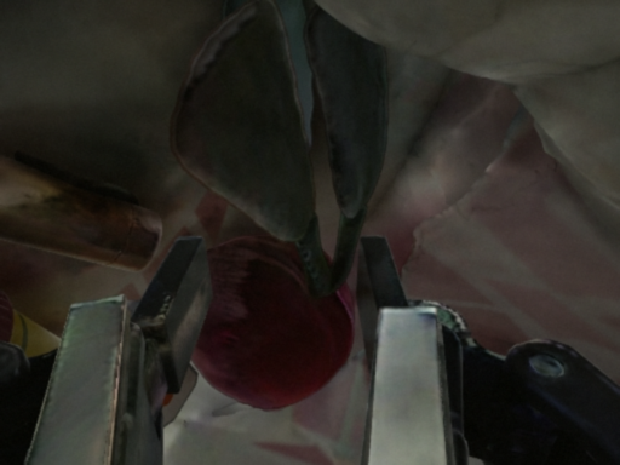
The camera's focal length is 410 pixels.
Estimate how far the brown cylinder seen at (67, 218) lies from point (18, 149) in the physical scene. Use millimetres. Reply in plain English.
The segment joining point (18, 149) and the brown cylinder seen at (67, 218) has a length of 28 mm.
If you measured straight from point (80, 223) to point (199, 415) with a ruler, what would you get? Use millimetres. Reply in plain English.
Measured in 3D, the distance from point (80, 223) to point (199, 415) is 142 mm.
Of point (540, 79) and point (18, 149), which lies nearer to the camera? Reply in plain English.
Between point (540, 79) and point (18, 149), the one that comes first in depth is point (540, 79).
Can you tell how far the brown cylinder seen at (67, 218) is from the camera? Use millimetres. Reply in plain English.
The brown cylinder seen at (67, 218) has a depth from the camera of 132 mm.
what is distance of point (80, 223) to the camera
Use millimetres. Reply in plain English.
The distance between the lens and point (80, 223) is 135 mm.
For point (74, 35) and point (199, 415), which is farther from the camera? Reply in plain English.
Measured from the camera, the farther of point (74, 35) and point (199, 415) is point (199, 415).
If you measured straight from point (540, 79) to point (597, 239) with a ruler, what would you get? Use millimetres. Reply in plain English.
Point (540, 79) and point (597, 239) are 42 mm apart.
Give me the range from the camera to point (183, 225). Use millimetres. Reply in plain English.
Point (183, 225) has a depth from the camera of 183 mm.
